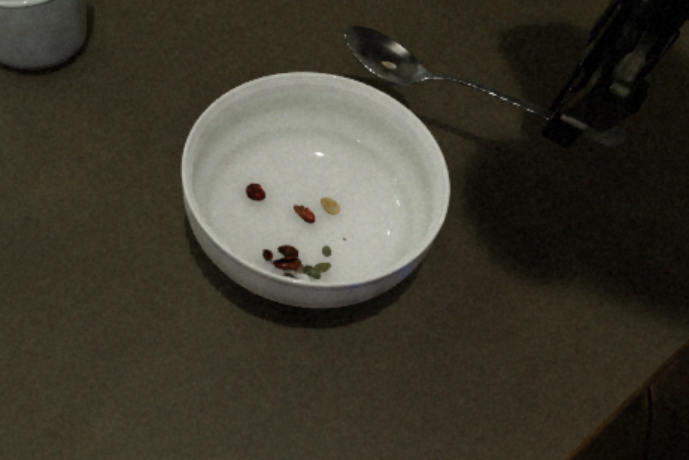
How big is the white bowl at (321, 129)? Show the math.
Actual span: about 16.0 cm
Opposite edges: (183, 189), (450, 189)
Span in pixels = 450 - 183 = 267 px
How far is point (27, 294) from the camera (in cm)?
46.0
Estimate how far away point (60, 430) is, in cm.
41.6
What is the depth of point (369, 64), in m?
0.516
